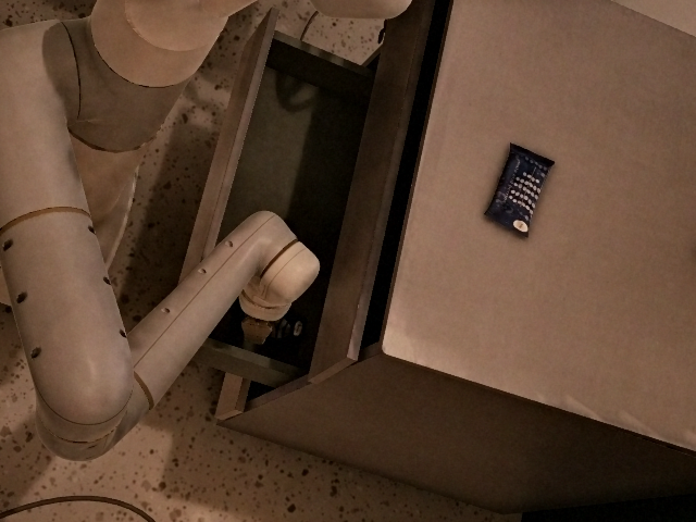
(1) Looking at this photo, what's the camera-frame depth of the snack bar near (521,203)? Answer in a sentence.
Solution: It's about 5.3 feet away.
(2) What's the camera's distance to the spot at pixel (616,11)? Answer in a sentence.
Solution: I'd say 5.8 feet.
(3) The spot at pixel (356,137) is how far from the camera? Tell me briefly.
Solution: About 7.1 feet from the camera.
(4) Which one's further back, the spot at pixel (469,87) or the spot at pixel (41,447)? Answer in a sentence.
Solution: The spot at pixel (41,447) is further.
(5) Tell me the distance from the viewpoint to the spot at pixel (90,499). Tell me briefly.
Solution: About 7.1 feet from the camera.
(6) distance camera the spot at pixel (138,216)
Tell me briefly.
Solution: Approximately 7.7 feet.
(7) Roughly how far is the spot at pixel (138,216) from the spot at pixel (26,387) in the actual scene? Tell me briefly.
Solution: Approximately 1.3 feet.
